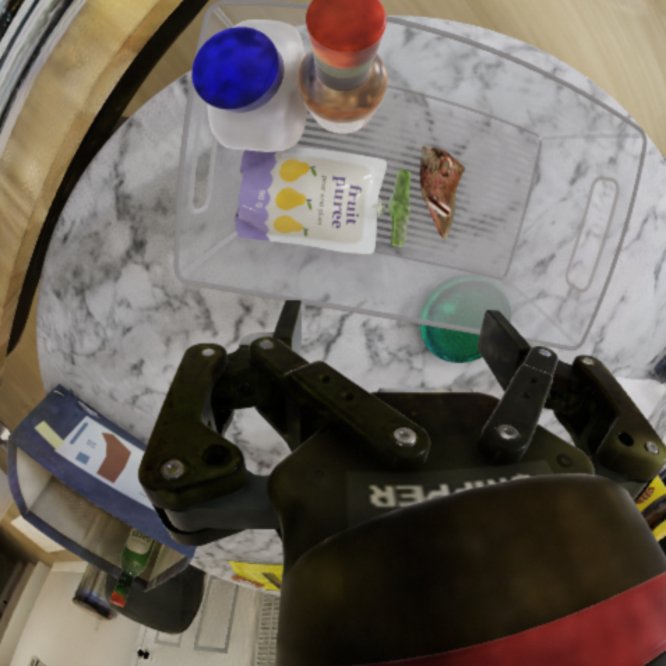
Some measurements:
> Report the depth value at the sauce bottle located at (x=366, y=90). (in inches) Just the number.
5.3
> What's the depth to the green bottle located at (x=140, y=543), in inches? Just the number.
18.2
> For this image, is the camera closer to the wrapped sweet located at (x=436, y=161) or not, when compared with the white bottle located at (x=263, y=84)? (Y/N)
N
